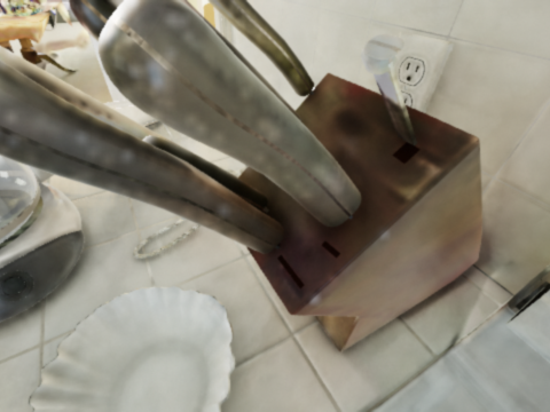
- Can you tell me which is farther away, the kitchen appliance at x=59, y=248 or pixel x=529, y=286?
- The kitchen appliance at x=59, y=248
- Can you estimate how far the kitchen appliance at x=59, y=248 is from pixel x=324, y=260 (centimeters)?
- 32.2 centimetres
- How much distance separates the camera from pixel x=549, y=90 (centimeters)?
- 24.5 centimetres
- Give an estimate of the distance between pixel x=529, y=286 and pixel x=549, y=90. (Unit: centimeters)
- 16.8 centimetres
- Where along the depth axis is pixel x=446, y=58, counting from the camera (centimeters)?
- 30.2 centimetres
